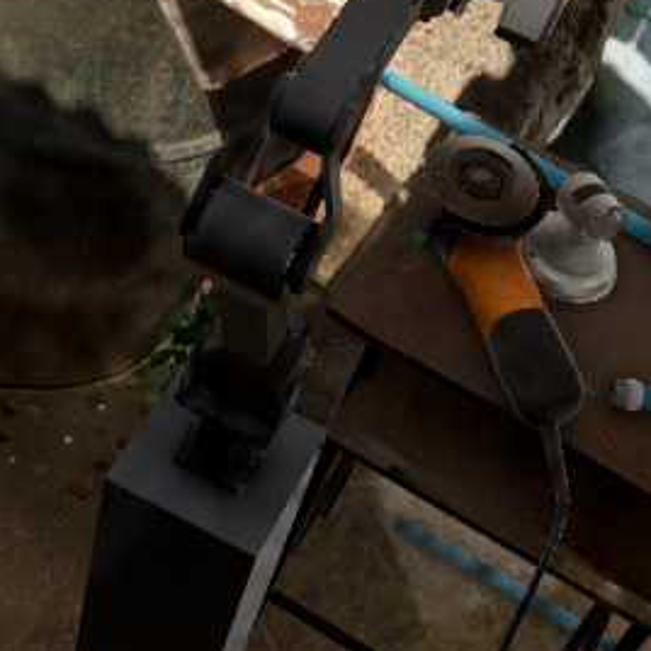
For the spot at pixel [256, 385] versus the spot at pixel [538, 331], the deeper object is the spot at pixel [538, 331].
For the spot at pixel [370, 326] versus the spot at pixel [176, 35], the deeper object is the spot at pixel [176, 35].
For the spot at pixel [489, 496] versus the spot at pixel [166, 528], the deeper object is the spot at pixel [489, 496].
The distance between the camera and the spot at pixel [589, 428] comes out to 126 cm.
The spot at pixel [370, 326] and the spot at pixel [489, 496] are 21 cm apart.
